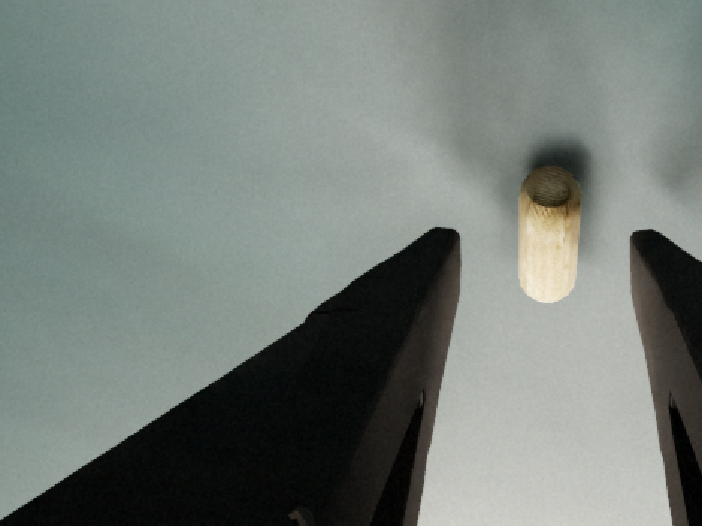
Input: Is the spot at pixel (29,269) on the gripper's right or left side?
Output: left
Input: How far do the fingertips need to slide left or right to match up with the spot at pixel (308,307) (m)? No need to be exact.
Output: left 0.04 metres
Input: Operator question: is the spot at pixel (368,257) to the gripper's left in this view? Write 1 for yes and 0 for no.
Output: 1
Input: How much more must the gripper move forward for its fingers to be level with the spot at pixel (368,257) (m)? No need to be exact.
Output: 0.02 metres
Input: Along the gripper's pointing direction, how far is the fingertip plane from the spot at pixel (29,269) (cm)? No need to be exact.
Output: 2 centimetres
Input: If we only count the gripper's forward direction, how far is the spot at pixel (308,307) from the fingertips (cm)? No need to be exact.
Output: 2 centimetres
